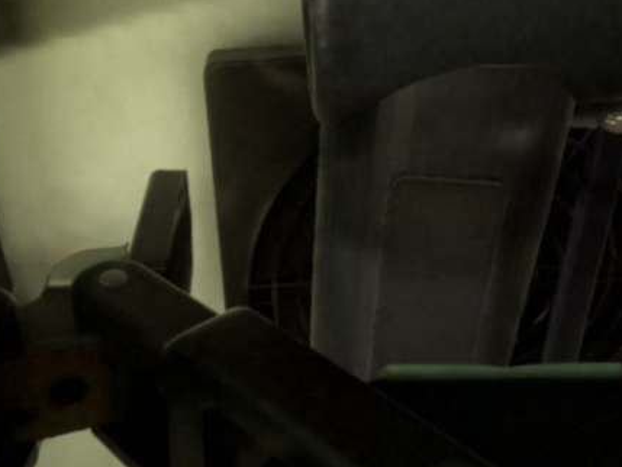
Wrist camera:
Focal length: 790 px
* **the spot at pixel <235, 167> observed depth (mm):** 187
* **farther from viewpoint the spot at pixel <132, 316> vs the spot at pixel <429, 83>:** spot at pixel <429, 83>
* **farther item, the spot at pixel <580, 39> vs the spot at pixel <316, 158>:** spot at pixel <316, 158>
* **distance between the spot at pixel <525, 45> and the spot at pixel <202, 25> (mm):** 82
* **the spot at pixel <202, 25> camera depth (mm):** 183
